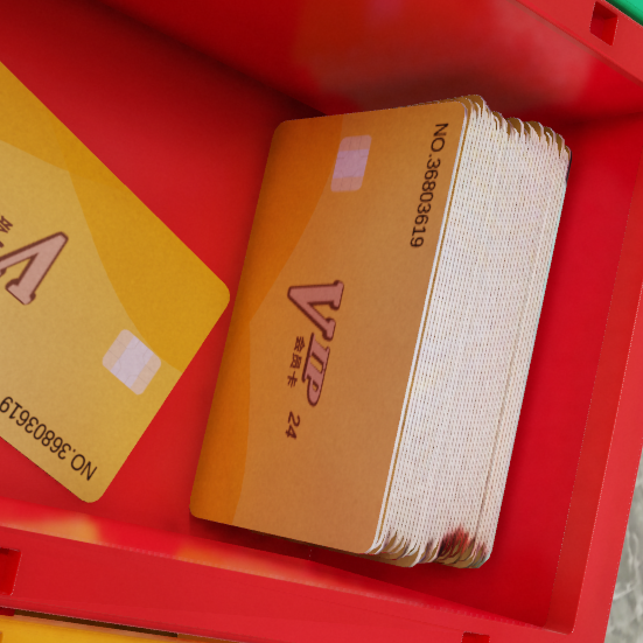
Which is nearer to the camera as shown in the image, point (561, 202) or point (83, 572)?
point (83, 572)

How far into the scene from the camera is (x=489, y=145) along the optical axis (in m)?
0.250

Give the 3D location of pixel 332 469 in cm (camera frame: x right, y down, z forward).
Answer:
(0.2, 2.8, 24.6)

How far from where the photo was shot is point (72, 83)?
0.840 feet

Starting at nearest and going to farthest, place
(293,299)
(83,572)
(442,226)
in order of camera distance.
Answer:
(83,572)
(442,226)
(293,299)

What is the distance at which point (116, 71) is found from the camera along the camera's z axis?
0.262 m

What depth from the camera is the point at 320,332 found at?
0.848 feet

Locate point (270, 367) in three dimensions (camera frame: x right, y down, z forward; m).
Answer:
(-0.010, 0.009, 0.266)

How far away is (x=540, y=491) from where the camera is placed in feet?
0.815

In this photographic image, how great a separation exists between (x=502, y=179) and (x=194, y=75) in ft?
0.222

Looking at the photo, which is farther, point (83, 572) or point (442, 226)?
point (442, 226)

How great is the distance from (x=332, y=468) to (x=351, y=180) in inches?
2.29

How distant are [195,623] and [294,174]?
11.9 centimetres

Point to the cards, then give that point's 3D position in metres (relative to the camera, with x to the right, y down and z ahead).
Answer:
(514,364), at (0.037, 0.008, 0.255)

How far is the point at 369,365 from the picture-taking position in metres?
0.246

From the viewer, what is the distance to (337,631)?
0.199 metres

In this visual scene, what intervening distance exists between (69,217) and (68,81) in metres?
0.026

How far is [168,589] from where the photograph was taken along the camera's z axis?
180 mm
